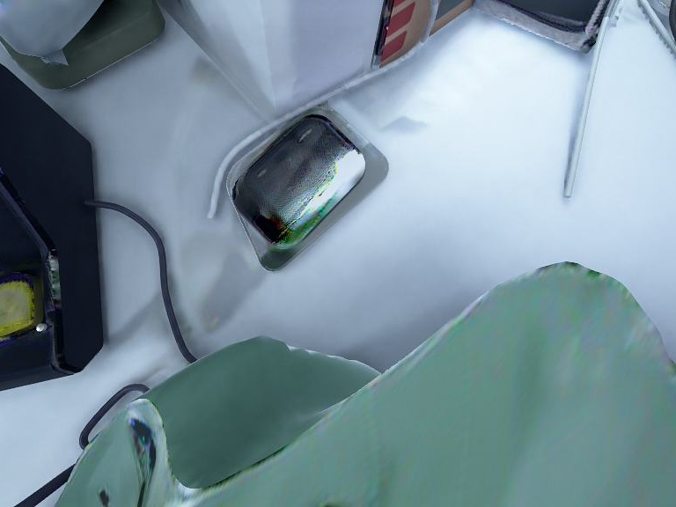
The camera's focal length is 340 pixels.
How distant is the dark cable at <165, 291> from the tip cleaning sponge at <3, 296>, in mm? 80 mm
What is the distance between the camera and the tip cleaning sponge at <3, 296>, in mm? 185 mm
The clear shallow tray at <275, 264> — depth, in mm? 231 mm
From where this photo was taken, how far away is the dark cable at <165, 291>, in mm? 224 mm
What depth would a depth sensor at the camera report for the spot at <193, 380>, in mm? 127 mm
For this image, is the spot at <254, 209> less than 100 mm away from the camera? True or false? false
